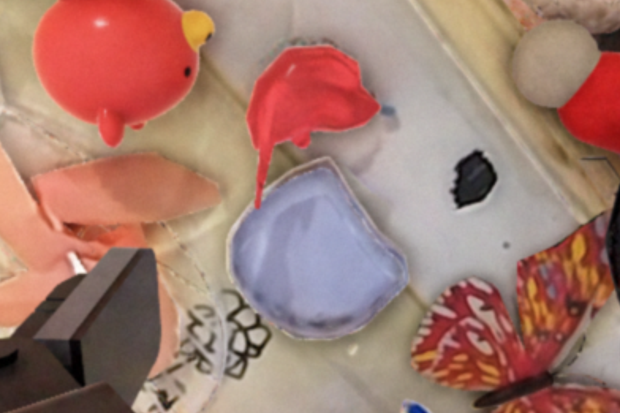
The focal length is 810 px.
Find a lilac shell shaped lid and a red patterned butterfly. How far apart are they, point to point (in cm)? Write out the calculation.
Lilac shell shaped lid: at (337, 276), depth ≈ 41.9 cm
Red patterned butterfly: at (557, 304), depth ≈ 42.4 cm
Gap across the image ≈ 11.6 cm
Depth gap = 42.4 - 41.9 = 0.5 cm
Total distance = sqrt(gap across the image^2 + depth gap^2) = sqrt(11.6^2 + 0.5^2) = 11.6 cm
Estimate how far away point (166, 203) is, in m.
0.398
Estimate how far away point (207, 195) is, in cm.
39.8
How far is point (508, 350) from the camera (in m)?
0.431
